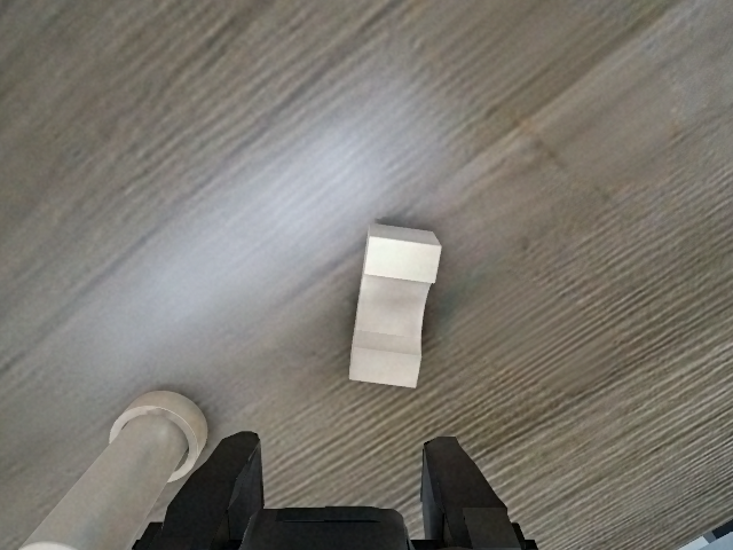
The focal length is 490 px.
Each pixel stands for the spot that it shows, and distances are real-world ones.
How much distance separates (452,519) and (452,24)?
17.6 cm

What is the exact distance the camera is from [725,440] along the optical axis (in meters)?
0.241

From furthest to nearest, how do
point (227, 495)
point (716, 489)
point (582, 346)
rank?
point (716, 489)
point (582, 346)
point (227, 495)

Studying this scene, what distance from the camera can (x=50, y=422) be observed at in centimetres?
24.0

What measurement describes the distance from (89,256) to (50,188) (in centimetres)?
3.3

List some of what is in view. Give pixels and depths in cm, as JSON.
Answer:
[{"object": "tall cream cylinder", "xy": [108, 523], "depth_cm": 16.5}, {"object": "cream arch", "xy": [411, 265], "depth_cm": 18.9}]

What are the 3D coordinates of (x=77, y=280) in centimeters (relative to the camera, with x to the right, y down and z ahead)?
(-13.2, 0.2, 22.1)

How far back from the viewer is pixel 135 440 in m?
0.203

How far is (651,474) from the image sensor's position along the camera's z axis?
0.246 m

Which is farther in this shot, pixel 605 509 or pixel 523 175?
pixel 605 509

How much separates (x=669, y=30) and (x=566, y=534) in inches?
9.57

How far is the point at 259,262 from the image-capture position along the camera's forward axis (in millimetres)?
219

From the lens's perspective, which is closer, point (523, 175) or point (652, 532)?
point (523, 175)

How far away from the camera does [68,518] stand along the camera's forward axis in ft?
0.525

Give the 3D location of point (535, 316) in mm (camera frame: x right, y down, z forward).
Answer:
(78, 19, 225)

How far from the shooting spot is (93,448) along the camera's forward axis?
0.800 ft

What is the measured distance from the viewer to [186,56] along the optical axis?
0.197m

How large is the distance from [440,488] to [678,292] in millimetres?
161
